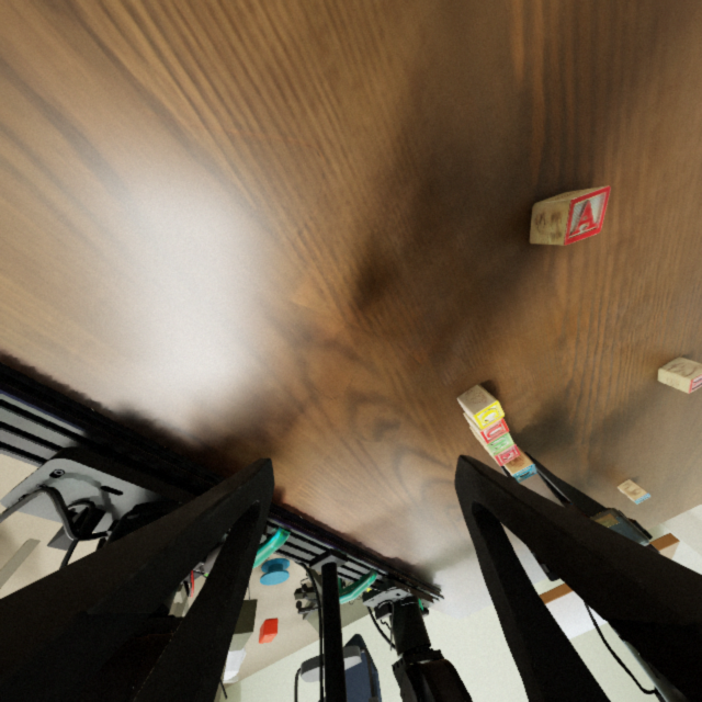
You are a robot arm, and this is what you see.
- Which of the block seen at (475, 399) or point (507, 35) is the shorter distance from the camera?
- point (507, 35)
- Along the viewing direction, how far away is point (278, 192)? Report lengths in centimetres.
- approximately 14.5 cm
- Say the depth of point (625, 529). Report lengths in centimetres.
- approximately 18.1 cm
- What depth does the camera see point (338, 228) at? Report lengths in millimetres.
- approximately 161 mm
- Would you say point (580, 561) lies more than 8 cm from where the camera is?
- no
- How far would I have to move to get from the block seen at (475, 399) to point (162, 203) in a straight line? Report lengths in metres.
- approximately 0.308 m
